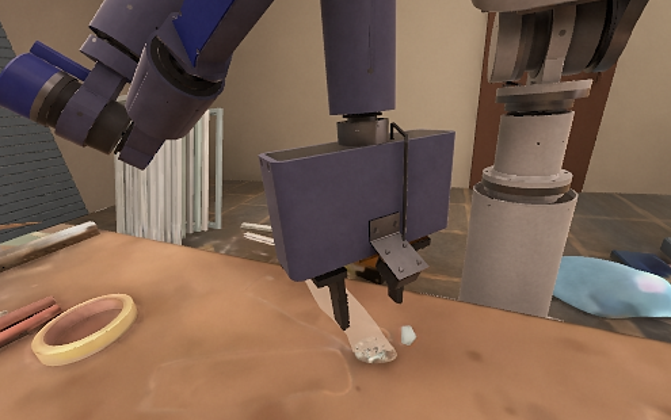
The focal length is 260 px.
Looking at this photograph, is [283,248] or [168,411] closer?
[283,248]

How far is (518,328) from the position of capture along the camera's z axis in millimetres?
291

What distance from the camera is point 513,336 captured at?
0.282 m

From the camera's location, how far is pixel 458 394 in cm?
23.1

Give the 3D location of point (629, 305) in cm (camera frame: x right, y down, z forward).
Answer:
(129.4, 42.6, 121.8)

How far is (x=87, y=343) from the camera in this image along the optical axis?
0.288m

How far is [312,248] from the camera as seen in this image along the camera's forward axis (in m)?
0.175

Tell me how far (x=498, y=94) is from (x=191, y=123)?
19.09 inches

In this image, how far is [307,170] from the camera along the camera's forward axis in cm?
15.7

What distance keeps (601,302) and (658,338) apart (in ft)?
0.622

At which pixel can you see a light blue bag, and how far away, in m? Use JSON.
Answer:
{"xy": [601, 281], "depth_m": 1.300}

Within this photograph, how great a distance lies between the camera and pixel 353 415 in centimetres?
22.1

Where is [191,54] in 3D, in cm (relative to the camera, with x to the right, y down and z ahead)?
(-11.2, -11.9, 20.0)

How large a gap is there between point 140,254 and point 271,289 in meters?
0.324

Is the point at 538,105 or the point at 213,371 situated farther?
the point at 538,105

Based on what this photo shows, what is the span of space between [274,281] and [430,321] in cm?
22.3

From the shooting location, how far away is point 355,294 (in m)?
0.358

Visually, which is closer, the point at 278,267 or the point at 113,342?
the point at 113,342
